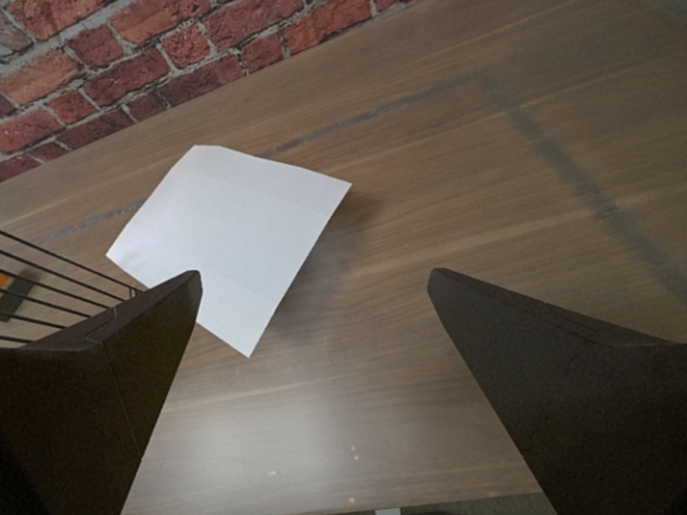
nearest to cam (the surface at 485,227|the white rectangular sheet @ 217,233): the white rectangular sheet @ 217,233
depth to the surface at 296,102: 20.4in
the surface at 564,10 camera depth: 20.4in
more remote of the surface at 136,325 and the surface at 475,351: the surface at 475,351
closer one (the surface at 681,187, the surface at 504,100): the surface at 681,187
